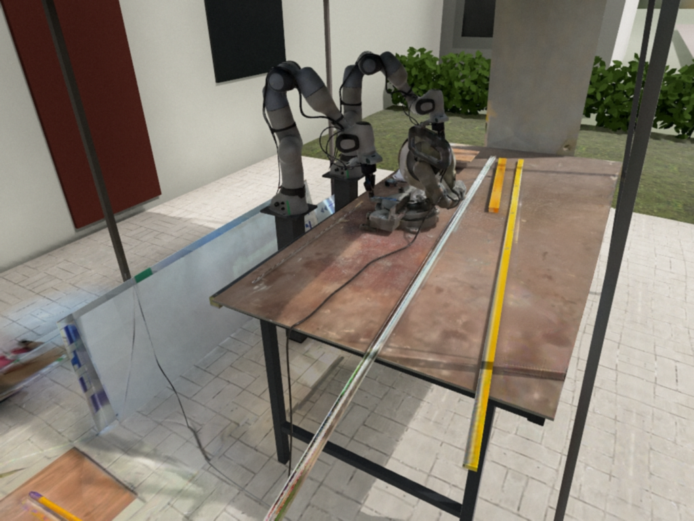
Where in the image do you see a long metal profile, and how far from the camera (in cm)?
(331, 420), 123.6 cm

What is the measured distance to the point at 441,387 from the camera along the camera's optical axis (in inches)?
97.60

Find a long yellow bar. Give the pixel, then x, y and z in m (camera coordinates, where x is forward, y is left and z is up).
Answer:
(501,171), at (2.875, -0.952, 0.548)

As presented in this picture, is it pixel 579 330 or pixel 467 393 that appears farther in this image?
pixel 579 330

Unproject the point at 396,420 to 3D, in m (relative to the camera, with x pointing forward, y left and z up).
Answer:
(2.293, -0.244, -0.782)

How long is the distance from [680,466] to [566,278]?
3.492 feet

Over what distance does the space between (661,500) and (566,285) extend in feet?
3.32

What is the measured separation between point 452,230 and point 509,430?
0.99 m

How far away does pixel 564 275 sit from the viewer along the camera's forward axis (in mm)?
1864

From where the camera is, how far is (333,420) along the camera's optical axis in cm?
122.7

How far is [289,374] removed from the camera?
165.6 centimetres

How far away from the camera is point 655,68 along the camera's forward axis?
94.8cm

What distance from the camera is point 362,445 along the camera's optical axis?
2.17m

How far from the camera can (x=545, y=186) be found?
2709mm

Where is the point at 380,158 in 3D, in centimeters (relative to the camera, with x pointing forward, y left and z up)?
(213.8, -15.3, 46.6)

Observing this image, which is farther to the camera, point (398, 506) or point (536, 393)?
point (398, 506)

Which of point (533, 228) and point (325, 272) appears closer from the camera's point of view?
point (325, 272)

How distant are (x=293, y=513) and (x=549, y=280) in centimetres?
138.2

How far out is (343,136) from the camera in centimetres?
212.3
